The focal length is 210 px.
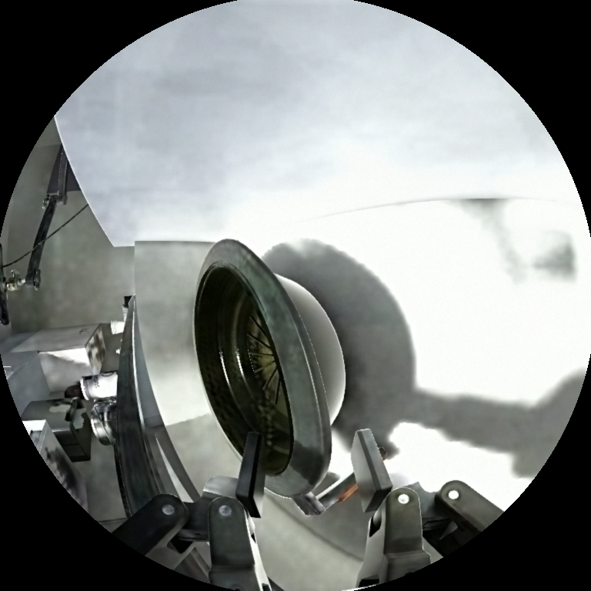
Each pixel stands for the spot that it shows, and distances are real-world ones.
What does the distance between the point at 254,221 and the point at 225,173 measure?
0.079 meters

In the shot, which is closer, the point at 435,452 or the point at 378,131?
the point at 378,131

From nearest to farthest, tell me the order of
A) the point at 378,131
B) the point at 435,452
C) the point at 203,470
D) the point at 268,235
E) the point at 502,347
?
the point at 378,131
the point at 502,347
the point at 435,452
the point at 268,235
the point at 203,470

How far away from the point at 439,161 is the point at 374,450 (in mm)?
111

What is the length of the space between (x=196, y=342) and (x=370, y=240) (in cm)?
18.4

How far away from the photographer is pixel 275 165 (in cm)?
6.3

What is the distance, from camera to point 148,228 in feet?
0.426

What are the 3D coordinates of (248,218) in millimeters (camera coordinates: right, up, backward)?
(-32, 54, -135)

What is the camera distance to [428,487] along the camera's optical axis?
0.263 ft

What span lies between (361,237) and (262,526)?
44.5 cm

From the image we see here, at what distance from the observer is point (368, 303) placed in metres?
0.119

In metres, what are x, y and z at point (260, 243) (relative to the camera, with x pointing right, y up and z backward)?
(-0.034, 0.050, -0.193)

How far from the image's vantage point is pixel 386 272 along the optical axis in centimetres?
10.9

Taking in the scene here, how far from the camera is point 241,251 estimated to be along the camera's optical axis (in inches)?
4.05

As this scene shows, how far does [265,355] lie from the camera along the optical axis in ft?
0.628

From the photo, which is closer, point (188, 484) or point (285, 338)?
point (285, 338)

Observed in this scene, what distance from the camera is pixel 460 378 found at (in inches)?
3.08
